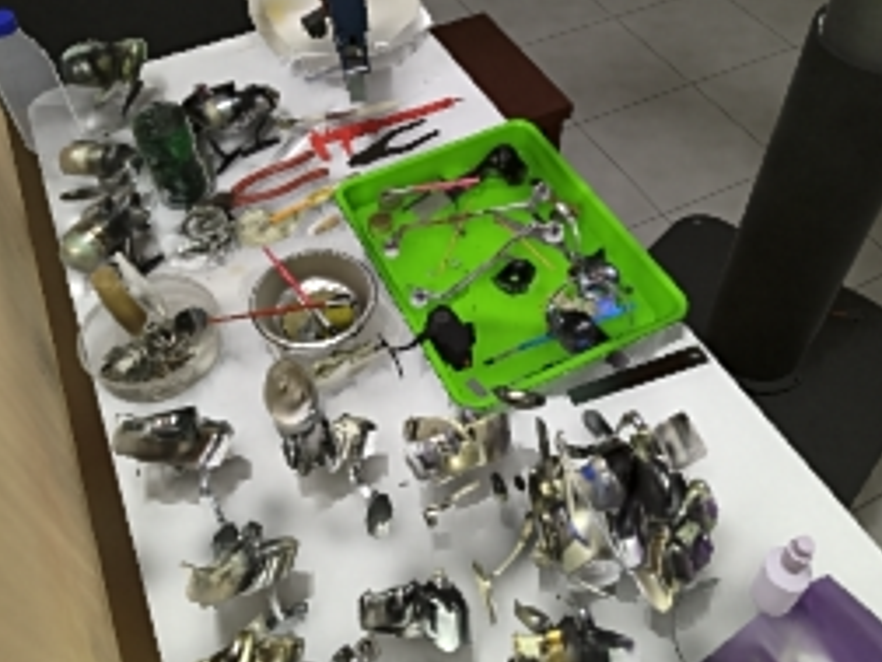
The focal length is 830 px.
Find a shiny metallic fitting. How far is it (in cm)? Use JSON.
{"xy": [691, 555], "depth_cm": 65.3}
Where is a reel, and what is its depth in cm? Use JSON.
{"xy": [85, 250], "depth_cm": 91.5}
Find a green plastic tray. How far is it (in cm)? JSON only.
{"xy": [484, 306], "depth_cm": 95.4}
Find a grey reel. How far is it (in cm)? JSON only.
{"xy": [138, 436], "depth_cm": 72.6}
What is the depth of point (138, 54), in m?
1.113
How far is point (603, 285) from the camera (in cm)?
91.2
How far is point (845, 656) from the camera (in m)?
0.703
